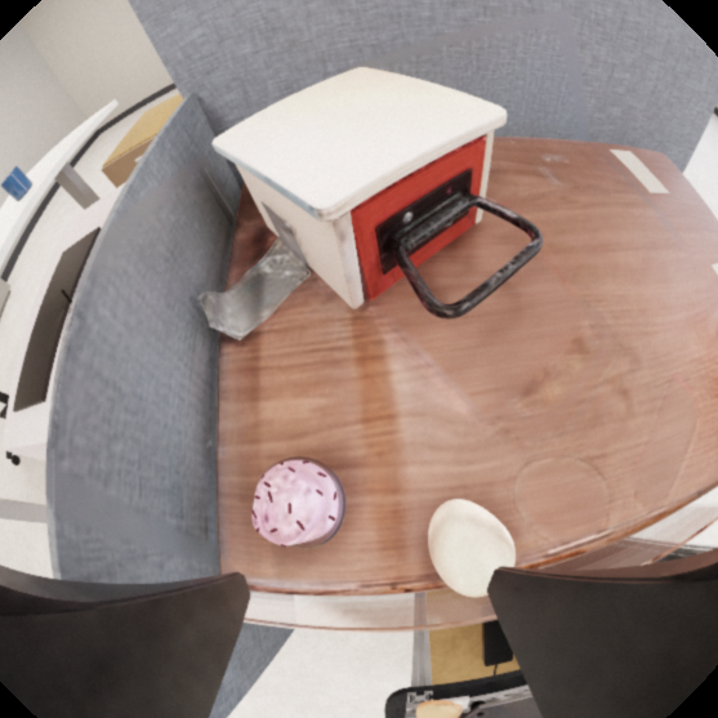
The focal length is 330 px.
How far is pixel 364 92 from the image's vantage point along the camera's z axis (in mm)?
177

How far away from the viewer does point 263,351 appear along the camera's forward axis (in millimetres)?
226

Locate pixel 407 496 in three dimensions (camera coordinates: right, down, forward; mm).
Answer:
(28, 79, 174)

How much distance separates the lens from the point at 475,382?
193mm

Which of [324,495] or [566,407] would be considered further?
[566,407]

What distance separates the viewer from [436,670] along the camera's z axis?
1.487 feet

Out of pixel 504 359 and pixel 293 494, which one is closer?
pixel 293 494

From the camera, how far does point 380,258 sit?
0.193 metres

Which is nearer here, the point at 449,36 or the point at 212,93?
the point at 449,36

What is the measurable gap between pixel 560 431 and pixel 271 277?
23.4 centimetres

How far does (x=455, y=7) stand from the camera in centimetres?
15.8

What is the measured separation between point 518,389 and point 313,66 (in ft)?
1.060

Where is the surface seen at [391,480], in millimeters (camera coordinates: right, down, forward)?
(19, 70, 180)

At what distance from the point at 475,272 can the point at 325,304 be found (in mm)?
111

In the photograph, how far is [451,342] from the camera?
0.205 metres

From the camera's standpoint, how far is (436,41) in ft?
0.641

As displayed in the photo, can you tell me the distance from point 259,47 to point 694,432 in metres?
0.471
